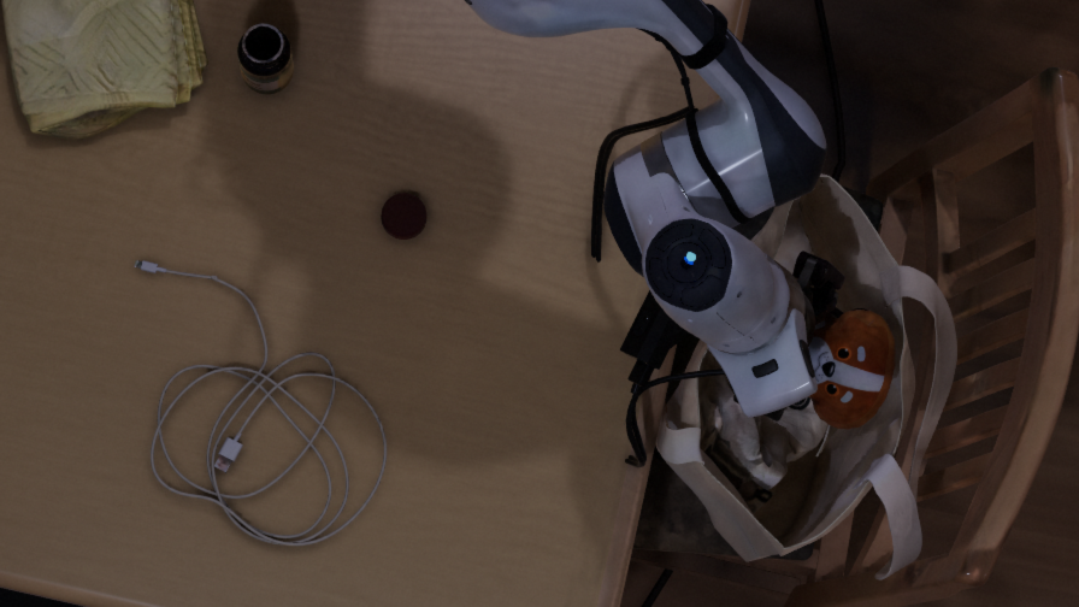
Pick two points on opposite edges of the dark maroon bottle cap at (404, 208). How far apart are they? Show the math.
Actual size ≈ 4.2 cm
Edge pixels: (404, 192), (404, 239)
Size in pixels = 239 - 192 = 47 px
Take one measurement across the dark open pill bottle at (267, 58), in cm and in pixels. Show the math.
Actual size ≈ 4.6 cm
Edge pixels: (239, 63), (292, 54)
Size in pixels = sqrt((292 - 239)^2 + (63 - 54)^2) = 54 px
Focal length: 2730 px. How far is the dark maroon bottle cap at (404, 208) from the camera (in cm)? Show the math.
Depth = focal length * actual size / size in pixels = 2730 * 4.2 / 47 = 244.0 cm
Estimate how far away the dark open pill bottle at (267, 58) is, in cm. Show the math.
Depth = focal length * actual size / size in pixels = 2730 * 4.6 / 54 = 232.6 cm
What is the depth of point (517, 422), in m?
2.390
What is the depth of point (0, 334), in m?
2.374
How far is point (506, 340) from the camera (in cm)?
240.8
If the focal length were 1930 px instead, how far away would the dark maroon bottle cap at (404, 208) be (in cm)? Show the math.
Depth = focal length * actual size / size in pixels = 1930 * 4.2 / 47 = 172.5 cm
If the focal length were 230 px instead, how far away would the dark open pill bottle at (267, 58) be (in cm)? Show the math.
Depth = focal length * actual size / size in pixels = 230 * 4.6 / 54 = 19.6 cm
